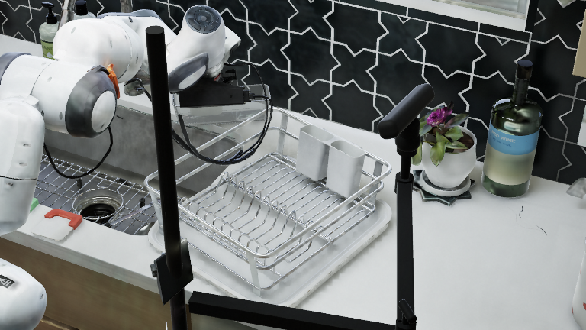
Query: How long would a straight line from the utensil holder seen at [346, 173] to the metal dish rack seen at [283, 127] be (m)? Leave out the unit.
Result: 0.2
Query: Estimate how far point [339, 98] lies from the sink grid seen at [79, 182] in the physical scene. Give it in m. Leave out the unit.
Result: 0.7
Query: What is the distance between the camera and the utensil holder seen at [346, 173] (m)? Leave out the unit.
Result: 1.9
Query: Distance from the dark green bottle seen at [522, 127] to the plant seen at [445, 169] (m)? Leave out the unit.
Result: 0.2
